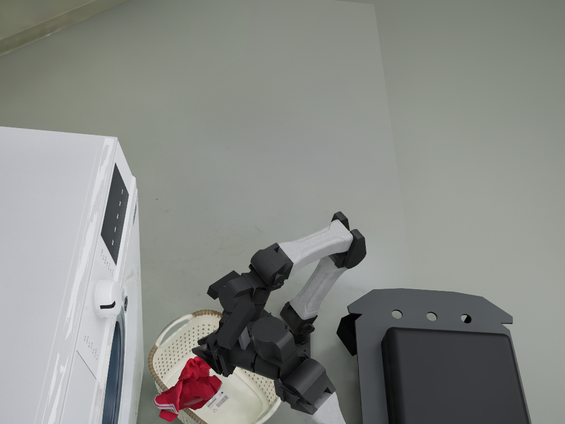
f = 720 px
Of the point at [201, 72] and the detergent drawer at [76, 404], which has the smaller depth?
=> The detergent drawer at [76, 404]
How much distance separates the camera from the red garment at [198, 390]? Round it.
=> Roughly 5ft
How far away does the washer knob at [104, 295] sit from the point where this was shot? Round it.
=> Roughly 3ft
